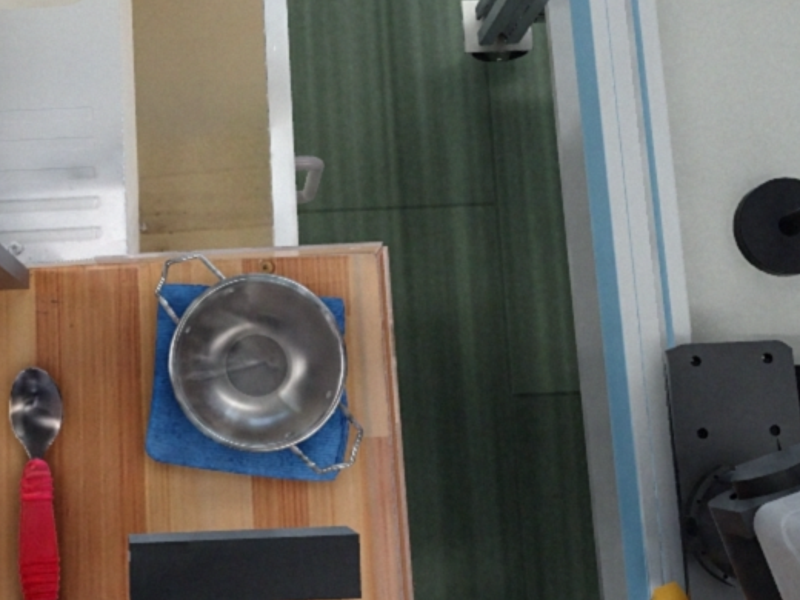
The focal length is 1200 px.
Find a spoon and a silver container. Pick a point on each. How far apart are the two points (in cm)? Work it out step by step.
Spoon: pixel (36, 570), depth ~ 65.6 cm
Silver container: pixel (286, 385), depth ~ 67.8 cm
Difference across the image ~ 16.9 cm
Depth difference = 67.8 - 65.6 = 2.2 cm
Straight-line distance = sqrt(difference across the image**2 + depth difference**2) = sqrt(16.9**2 + 2.2**2) = 17.0 cm
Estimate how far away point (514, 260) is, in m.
1.22
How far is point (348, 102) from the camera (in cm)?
124.6
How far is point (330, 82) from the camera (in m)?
1.25
